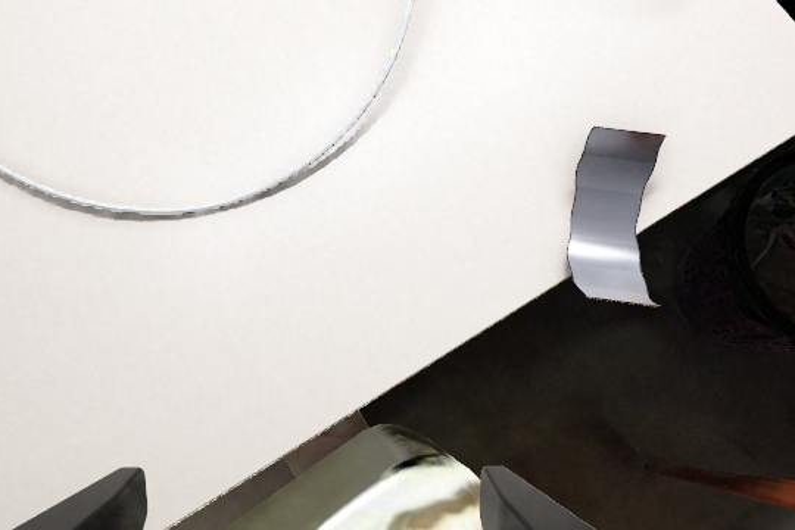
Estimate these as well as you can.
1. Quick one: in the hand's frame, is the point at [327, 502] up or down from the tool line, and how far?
13 centimeters down.
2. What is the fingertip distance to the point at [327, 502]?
23 centimeters.
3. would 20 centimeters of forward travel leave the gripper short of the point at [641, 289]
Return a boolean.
False
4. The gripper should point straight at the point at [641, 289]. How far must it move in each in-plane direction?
13 centimeters to the right and 0 centimeters up.
